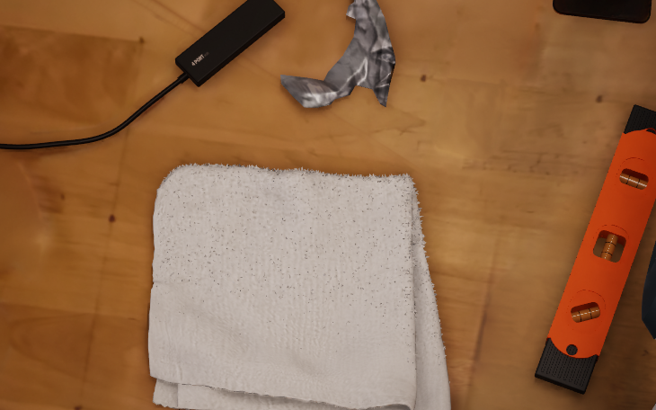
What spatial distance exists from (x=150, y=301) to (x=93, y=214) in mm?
93

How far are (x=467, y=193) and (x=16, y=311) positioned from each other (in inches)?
14.04

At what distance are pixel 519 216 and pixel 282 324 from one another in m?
0.20

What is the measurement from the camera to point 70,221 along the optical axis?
1826 mm

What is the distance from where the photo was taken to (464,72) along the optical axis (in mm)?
1874

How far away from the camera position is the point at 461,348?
1789 mm

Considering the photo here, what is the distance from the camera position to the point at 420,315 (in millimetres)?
1790

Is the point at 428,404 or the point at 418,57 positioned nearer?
the point at 428,404

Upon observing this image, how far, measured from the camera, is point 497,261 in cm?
181.5

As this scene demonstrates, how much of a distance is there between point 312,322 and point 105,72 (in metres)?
0.27

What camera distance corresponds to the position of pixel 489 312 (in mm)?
1799

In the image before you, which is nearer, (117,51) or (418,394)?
(418,394)

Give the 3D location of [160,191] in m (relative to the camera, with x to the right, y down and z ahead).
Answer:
(-0.128, -0.010, 1.812)

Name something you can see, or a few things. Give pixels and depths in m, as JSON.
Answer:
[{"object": "crumpled silver foil", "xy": [376, 70], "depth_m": 1.867}, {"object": "white cloth", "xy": [363, 336], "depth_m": 1.781}, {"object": "black usb hub", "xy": [237, 25], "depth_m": 1.876}]

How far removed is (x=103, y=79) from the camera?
1.87 metres

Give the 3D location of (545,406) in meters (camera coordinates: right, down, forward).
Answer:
(0.162, 0.150, 1.772)

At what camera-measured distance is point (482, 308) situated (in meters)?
1.80
